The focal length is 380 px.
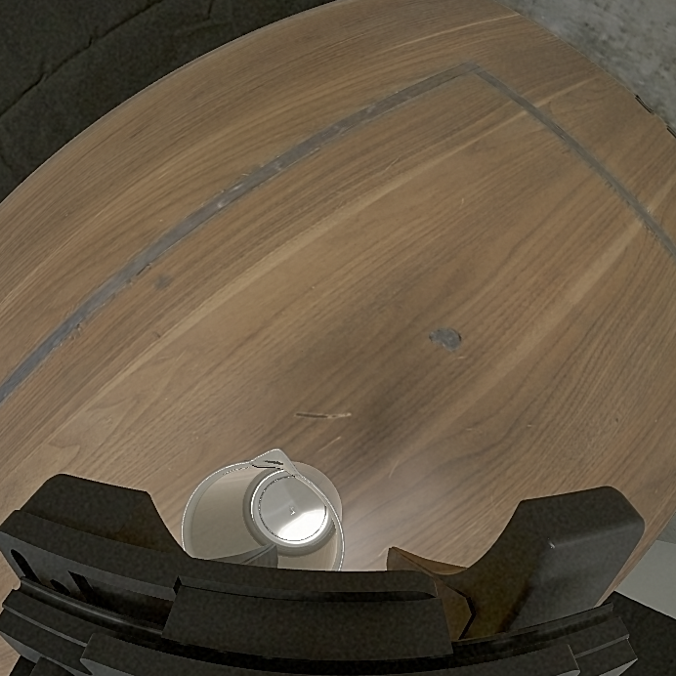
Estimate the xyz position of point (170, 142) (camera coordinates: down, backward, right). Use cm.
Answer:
(-20.7, -34.2, -17.8)

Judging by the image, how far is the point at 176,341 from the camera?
28.0cm

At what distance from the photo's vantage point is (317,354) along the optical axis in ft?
0.895

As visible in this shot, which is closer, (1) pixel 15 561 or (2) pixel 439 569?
(1) pixel 15 561

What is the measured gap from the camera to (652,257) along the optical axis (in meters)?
0.282

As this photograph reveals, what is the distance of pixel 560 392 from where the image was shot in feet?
0.839

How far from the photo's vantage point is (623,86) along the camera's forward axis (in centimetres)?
35.6

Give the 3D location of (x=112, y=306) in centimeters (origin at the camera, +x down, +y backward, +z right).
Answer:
(-2.7, -29.2, -19.6)

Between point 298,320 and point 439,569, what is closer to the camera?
point 439,569

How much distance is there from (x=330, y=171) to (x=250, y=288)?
129 mm

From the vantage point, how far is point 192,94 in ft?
1.192

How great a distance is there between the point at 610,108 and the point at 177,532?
2.131 ft

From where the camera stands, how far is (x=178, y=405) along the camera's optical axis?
267 millimetres

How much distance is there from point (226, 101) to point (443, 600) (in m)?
0.454

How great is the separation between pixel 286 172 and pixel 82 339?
23.7 centimetres

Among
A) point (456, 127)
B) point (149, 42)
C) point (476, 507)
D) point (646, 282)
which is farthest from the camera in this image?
point (149, 42)

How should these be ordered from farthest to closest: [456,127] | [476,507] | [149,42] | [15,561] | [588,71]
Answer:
1. [149,42]
2. [588,71]
3. [456,127]
4. [476,507]
5. [15,561]

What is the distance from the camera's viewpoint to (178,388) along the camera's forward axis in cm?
27.0

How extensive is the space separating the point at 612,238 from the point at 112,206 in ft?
1.610

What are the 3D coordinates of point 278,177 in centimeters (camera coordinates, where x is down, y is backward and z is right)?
(-14.4, -31.8, -5.3)

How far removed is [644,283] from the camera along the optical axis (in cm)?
27.5

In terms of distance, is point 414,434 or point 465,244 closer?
point 414,434

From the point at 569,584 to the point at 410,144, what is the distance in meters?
0.358
